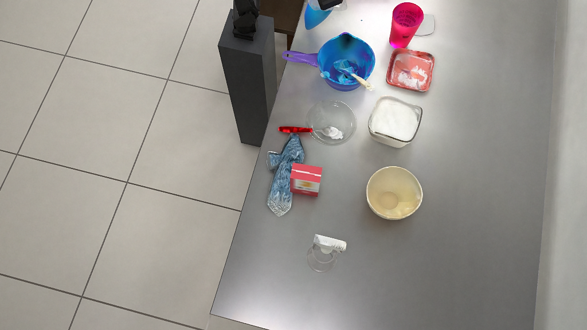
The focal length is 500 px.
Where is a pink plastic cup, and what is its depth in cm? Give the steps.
Pixel: (401, 19)
Edge pixels: (390, 44), (414, 4)
Size in the image = √((414 - 390)² + (44 - 4)²) = 47 px
Physical size ≈ 13.9 cm
Depth = focal length · physical size / size in the image = 500 · 13.9 / 47 = 147.9 cm
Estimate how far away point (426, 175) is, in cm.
139.1
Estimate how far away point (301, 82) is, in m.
1.49
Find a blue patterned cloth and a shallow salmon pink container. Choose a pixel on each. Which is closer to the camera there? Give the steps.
Blue patterned cloth: at (280, 200), depth ≈ 134.9 cm
Shallow salmon pink container: at (416, 74), depth ≈ 149.6 cm
Compare the depths: 134.9 < 149.6
Answer: blue patterned cloth
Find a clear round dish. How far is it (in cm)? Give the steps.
Pixel: (328, 110)
Edge pixels: (305, 122), (357, 122)
Size in the image = 357 - 305 = 52 px
Physical size ≈ 14.6 cm
Depth = focal length · physical size / size in the image = 500 · 14.6 / 52 = 140.4 cm
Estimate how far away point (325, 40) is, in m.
1.54
